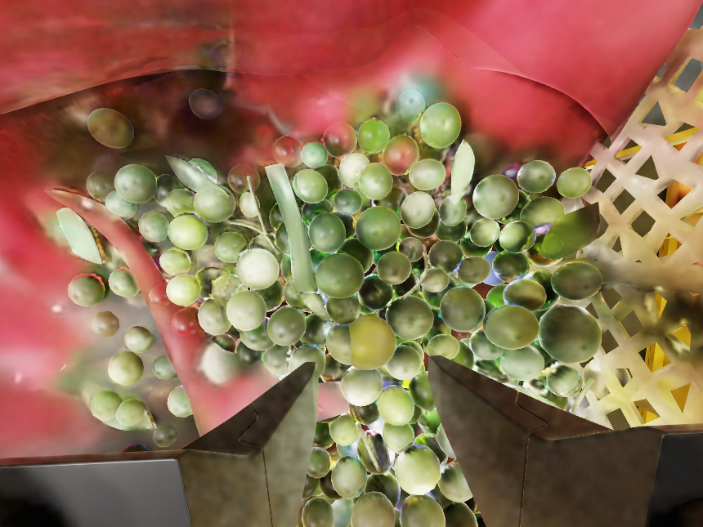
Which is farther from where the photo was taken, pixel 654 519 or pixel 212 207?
pixel 212 207

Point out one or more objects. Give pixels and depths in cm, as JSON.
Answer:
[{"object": "calamansi", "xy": [359, 392], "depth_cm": 14.8}]

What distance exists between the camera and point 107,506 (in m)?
0.033

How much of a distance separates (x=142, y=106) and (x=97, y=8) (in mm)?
107

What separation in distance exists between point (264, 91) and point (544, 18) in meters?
0.131

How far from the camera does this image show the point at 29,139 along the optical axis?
6.19 inches

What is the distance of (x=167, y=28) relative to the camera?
0.100m

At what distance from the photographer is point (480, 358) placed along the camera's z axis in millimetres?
163

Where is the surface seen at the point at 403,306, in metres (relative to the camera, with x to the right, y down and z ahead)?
(0.025, 0.022, 0.151)

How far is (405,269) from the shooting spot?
14.7 centimetres

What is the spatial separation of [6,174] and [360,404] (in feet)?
0.709

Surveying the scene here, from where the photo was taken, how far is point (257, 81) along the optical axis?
0.171 metres

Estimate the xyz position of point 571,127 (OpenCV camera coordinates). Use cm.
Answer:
(10.8, -6.6, 15.7)

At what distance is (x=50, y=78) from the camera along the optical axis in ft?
0.378

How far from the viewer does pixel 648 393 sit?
0.124 m

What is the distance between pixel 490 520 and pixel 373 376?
8.6 cm

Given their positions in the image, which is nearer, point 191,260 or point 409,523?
point 409,523

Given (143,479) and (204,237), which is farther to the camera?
(204,237)
